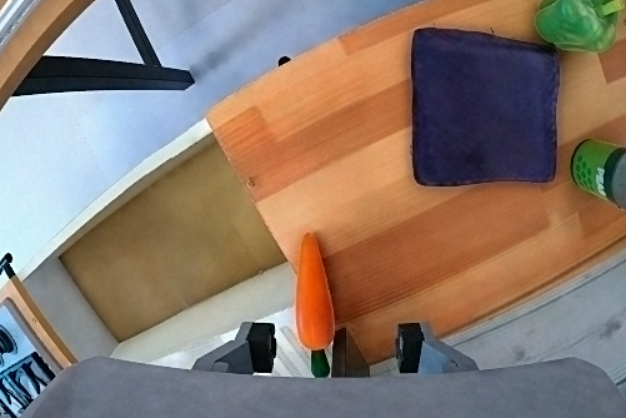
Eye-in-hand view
Need the left-right offset of the orange carrot wrt the fingertips. Report lengths in cm.
Answer: Left 2.0 centimeters.
Could you work out how far sideways the hand has to go to line up with the green bell pepper in cm?
Answer: Right 14.3 centimeters.
How far is the dark purple cloth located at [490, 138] from the end of the gripper fingers in cm?
Answer: 16.3 centimeters.
Determine the lateral and vertical displacement of the end effector required to align it with the can in the gripper's own frame. Report lengths in cm.
Answer: Right 18.2 centimeters, up 8.1 centimeters.
